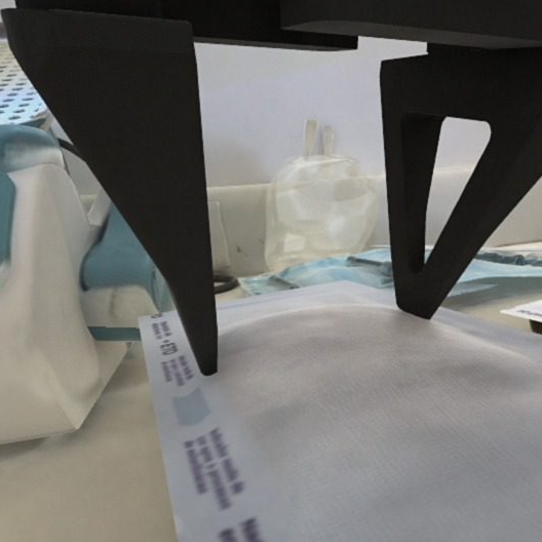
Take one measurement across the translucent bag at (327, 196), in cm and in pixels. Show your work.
Actual span ~ 12.9 cm
Opposite edges: (266, 196), (376, 196)
Span in pixels = 376 - 266 = 110 px
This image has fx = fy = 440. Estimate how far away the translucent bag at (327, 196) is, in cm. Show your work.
Depth = focal length * actual span / span in pixels = 440 * 12.9 / 110 = 51.6 cm
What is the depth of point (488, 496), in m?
0.061
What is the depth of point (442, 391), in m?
0.083
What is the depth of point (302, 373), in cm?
9.3
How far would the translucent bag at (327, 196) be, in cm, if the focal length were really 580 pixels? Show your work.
Depth = focal length * actual span / span in pixels = 580 * 12.9 / 110 = 68.0 cm
